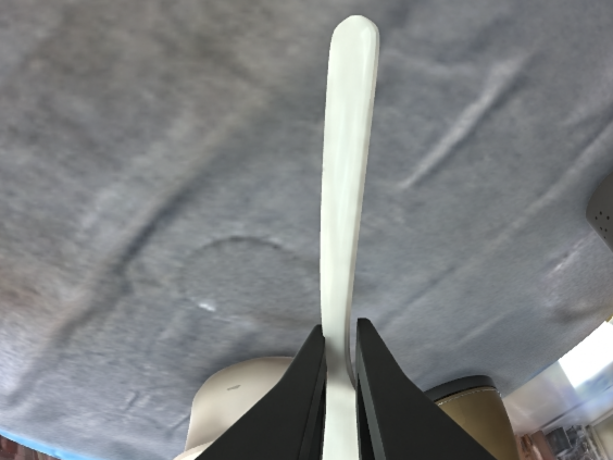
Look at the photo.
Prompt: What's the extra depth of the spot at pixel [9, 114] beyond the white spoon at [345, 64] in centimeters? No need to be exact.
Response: 9

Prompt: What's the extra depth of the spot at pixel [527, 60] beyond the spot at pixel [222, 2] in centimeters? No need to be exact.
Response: 4

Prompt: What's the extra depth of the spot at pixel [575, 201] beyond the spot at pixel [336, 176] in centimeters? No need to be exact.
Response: 22

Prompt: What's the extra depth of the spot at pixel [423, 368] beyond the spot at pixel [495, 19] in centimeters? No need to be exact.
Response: 26

